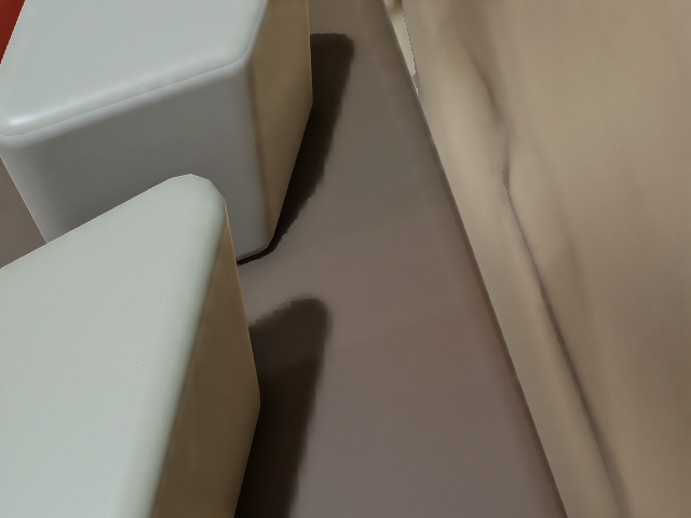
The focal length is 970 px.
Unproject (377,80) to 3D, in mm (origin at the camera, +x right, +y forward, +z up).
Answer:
(9, 285, 53)

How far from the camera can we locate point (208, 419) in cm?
16.9

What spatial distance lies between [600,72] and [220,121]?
0.080 metres

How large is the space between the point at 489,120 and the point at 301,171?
61mm

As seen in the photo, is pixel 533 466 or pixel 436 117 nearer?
pixel 533 466

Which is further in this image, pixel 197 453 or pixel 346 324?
pixel 346 324

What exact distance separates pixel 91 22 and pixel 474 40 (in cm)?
12.4

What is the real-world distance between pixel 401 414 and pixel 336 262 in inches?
1.77

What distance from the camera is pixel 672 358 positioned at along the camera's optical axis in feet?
0.642

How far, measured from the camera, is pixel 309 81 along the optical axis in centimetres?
26.3

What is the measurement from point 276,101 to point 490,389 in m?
0.088

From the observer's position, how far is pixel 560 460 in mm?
273

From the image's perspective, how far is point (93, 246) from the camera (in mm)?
145

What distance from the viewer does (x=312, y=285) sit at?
0.254 meters

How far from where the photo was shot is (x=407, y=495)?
22.9cm

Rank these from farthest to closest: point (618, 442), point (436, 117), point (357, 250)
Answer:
point (436, 117) → point (357, 250) → point (618, 442)

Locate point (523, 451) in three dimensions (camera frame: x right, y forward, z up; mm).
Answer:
(43, 236, -47)

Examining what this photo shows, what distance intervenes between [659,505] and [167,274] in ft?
0.431

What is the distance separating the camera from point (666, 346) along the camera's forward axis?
0.198 metres

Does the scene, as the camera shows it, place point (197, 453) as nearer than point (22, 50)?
Yes

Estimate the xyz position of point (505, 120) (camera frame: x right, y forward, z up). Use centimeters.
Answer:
(4.5, 27.1, 3.9)

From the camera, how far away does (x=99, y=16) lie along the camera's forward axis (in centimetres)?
18.9

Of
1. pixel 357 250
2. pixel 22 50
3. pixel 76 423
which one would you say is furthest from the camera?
pixel 357 250
